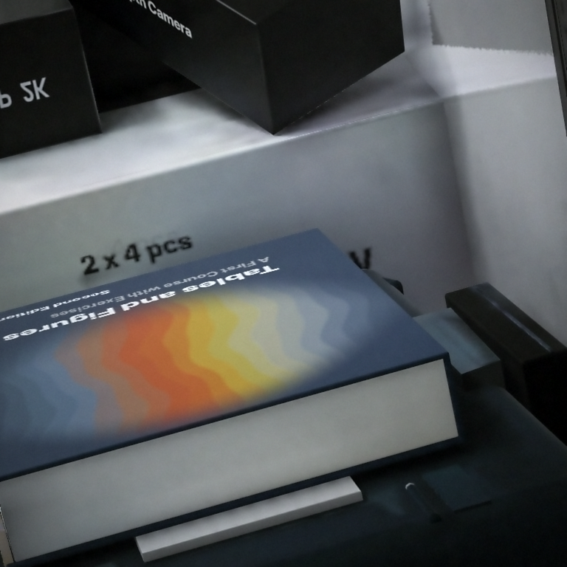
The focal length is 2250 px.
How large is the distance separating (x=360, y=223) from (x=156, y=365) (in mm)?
271

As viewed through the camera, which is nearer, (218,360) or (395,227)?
(218,360)

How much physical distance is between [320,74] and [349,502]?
371 mm

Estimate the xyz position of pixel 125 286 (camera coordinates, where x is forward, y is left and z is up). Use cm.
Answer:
(114.2, 8.0, -0.2)

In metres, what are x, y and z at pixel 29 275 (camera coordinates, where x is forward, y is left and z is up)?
(1.222, 0.138, 0.005)

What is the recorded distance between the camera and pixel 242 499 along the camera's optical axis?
3.103ft

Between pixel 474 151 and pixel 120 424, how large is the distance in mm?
317

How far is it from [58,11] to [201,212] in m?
0.15

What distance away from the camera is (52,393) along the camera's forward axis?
1005 millimetres

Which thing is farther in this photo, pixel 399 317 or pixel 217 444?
pixel 399 317

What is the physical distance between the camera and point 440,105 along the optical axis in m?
1.24

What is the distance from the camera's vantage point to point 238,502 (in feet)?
3.10

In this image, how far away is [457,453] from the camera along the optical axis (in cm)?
96.5

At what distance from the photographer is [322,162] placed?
1.24m

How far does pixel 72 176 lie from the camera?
124.6 centimetres

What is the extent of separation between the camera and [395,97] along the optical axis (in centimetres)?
126.8

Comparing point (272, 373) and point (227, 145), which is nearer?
point (272, 373)
